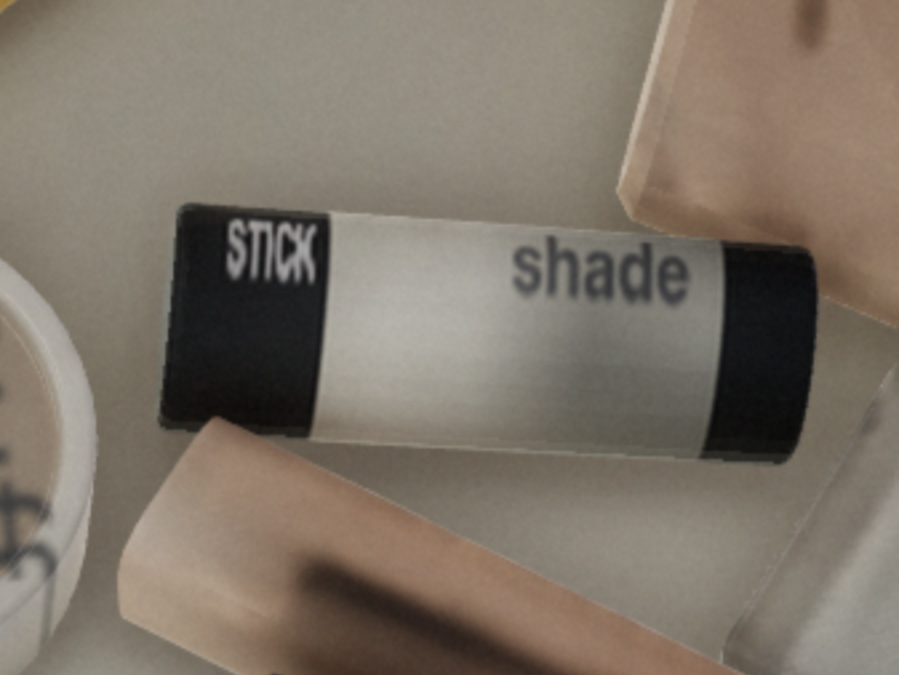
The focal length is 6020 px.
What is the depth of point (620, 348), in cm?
57.8
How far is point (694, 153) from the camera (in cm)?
59.1
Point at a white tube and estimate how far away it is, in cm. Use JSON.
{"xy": [417, 308], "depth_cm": 57.7}
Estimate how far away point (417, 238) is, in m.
0.580
